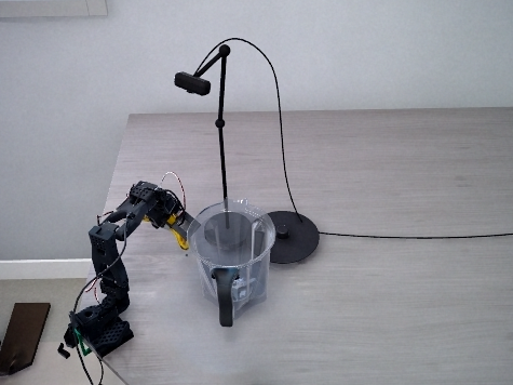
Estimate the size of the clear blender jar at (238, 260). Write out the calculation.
True size ≈ 24.0 cm
Endpoints: (221, 202), (252, 306)
Size in pixels = sqrt((252 - 221)^2 + (306 - 202)^2) = 109 px
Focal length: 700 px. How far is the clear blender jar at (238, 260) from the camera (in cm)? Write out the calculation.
Depth = focal length * true size / size in pixels = 700 * 24.0 / 109 = 154.1 cm
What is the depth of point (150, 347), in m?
1.465
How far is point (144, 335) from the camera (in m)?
1.488
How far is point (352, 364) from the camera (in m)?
1.427
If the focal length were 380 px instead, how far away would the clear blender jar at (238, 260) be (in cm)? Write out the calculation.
Depth = focal length * true size / size in pixels = 380 * 24.0 / 109 = 83.7 cm
